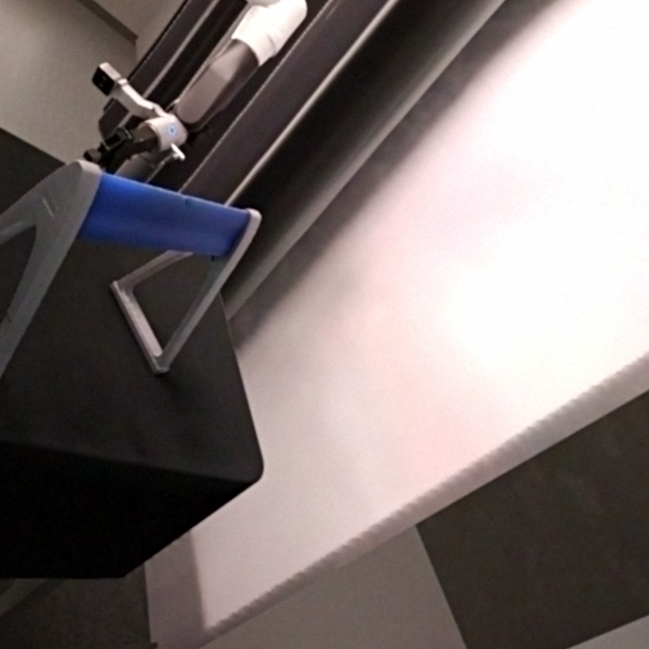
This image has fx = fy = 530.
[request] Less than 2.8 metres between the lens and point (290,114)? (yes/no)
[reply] Yes.
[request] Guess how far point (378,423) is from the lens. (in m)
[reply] Around 1.13 metres.
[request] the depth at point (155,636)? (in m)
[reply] Around 1.34 metres.
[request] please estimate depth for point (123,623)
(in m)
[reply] Around 1.31 metres.
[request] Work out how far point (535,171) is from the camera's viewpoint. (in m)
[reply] Around 1.09 metres.
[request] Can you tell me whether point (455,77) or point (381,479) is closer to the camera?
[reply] Point (381,479).
